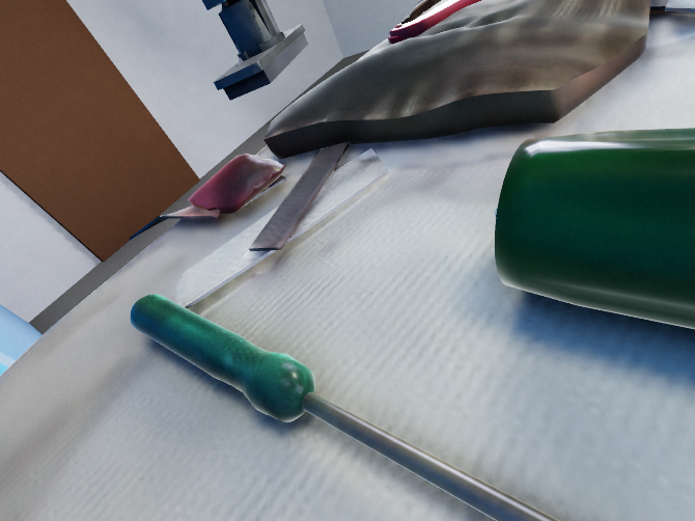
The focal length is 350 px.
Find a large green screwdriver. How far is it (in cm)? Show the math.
Pixel: (618, 232)
Edges: (684, 127), (684, 326)
Size in pixels = 326 - 127 = 199 px
Actual size ~ 2.2 cm
Distance = focal length * actual size / size in pixels = 350 * 2.2 / 199 = 3.9 cm
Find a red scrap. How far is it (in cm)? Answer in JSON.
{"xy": [239, 171], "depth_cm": 11.9}
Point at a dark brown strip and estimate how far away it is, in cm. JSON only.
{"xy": [317, 168], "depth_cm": 11.8}
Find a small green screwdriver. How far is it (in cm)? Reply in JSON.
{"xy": [258, 381], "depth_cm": 5.2}
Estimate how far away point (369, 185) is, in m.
0.100
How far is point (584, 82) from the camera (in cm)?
8.7
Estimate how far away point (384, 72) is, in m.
0.127
